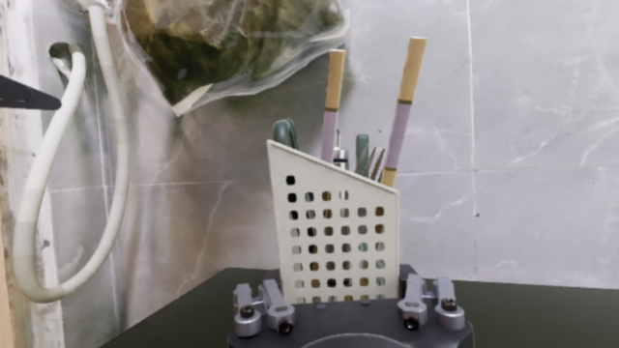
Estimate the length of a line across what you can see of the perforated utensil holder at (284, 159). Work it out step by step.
Real size ≈ 7.2 cm
Edge pixels: (274, 222), (399, 215)
Size in the image = √((399 - 274)² + (222 - 215)²) = 125 px
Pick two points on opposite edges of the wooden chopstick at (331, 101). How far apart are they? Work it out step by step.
Real size ≈ 6.0 cm
Edge pixels: (325, 161), (337, 49)
Size in the image = √((337 - 325)² + (161 - 49)²) = 113 px
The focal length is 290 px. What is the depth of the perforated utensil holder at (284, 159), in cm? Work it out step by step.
Depth = focal length × real size / size in the image = 290 × 7.2 / 125 = 16.7 cm
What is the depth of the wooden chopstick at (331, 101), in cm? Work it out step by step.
Depth = focal length × real size / size in the image = 290 × 6.0 / 113 = 15.4 cm
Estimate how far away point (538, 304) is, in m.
0.303
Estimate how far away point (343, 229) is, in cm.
19.4
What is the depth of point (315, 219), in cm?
17.0
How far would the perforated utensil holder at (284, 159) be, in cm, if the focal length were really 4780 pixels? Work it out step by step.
Depth = focal length × real size / size in the image = 4780 × 7.2 / 125 = 275.3 cm
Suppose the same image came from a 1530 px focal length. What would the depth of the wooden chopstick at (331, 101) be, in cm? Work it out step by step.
Depth = focal length × real size / size in the image = 1530 × 6.0 / 113 = 81.2 cm
